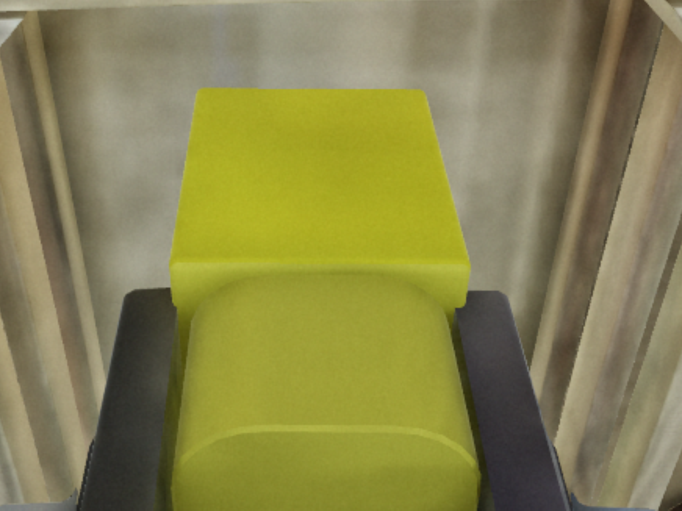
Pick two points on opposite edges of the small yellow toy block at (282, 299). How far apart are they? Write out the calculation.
Actual span ~ 3.1 cm
Edges: (172, 299), (465, 299)
Span in the image = 465 - 172 = 293 px
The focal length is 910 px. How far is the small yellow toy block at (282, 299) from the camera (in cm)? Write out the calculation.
Distance = focal length * actual span / span in the image = 910 * 3.1 / 293 = 9.6 cm
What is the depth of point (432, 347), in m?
0.087
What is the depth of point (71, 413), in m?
0.181
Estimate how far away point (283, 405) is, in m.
0.079
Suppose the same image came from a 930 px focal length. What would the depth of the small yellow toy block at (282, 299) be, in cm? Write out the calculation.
Distance = focal length * actual span / span in the image = 930 * 3.1 / 293 = 9.8 cm
